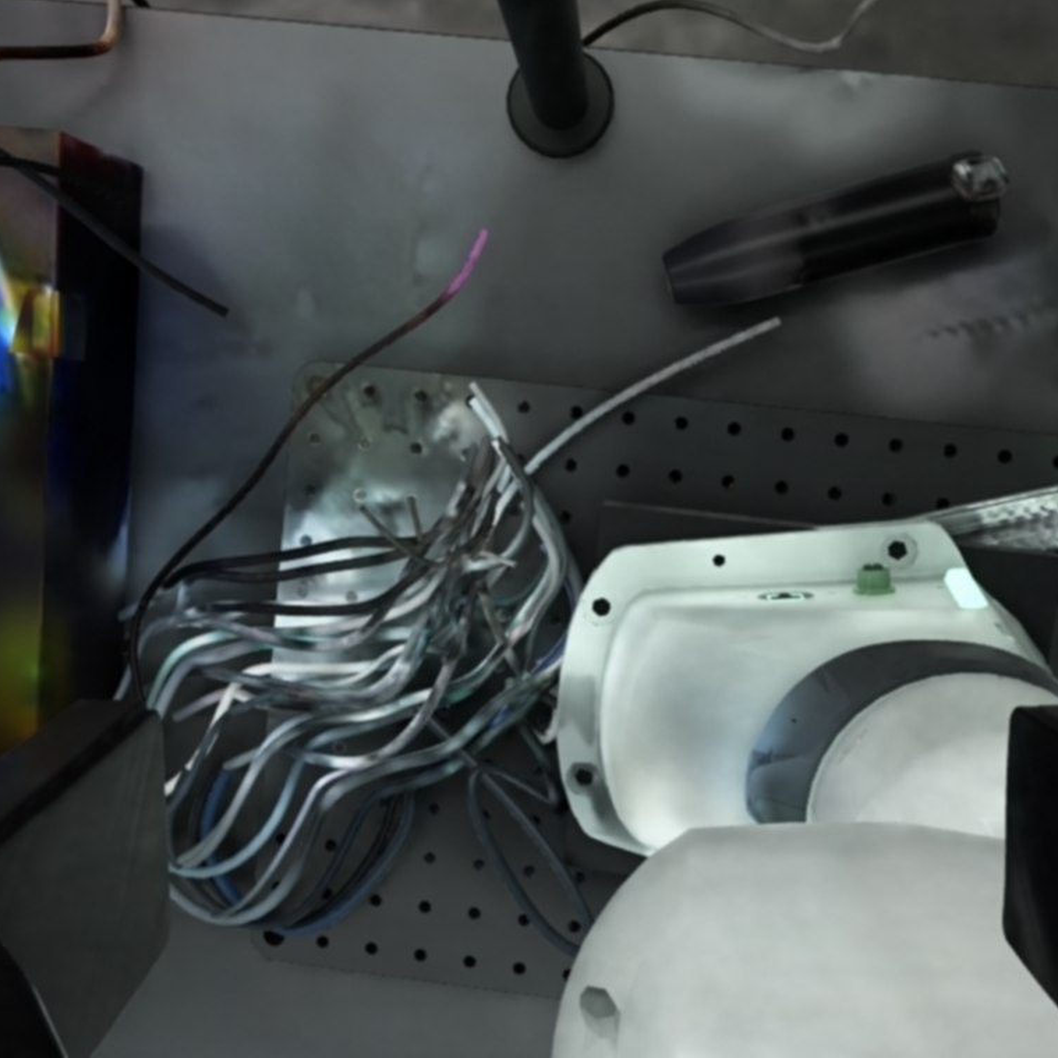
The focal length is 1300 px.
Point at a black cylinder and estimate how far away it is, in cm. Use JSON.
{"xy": [764, 253], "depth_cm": 58.7}
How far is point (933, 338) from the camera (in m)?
0.623
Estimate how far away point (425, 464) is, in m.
0.633
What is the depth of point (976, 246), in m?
0.617
